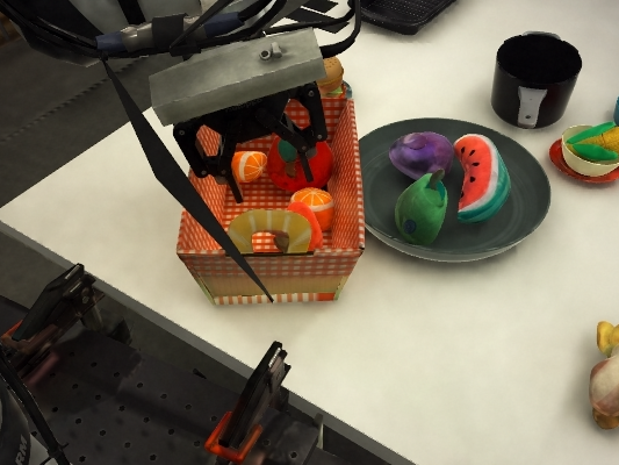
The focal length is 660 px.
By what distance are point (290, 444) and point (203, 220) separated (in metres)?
0.282

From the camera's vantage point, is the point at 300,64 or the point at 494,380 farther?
the point at 494,380

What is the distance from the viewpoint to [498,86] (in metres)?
0.898

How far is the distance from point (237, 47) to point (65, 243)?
373 mm

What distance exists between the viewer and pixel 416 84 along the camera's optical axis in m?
1.002

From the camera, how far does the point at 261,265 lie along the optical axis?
0.638m

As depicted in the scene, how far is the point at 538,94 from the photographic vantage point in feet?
2.780

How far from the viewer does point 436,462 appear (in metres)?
0.571

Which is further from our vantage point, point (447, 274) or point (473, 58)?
point (473, 58)

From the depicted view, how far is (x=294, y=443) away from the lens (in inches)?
21.36

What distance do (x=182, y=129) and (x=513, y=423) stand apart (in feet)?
1.324

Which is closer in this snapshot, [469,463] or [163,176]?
[163,176]

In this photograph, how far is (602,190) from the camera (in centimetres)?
82.4

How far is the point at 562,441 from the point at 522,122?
0.401 m

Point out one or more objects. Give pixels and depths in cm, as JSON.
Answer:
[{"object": "corn", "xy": [616, 143], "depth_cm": 79.7}, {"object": "black pot", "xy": [517, 92], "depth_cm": 87.3}, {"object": "melon", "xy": [492, 191], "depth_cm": 72.8}]

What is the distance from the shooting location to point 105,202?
815mm

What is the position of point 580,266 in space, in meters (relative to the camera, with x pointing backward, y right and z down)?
(-0.732, 0.304, 0.038)

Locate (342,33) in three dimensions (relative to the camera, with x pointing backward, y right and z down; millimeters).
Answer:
(-1116, 55, -338)
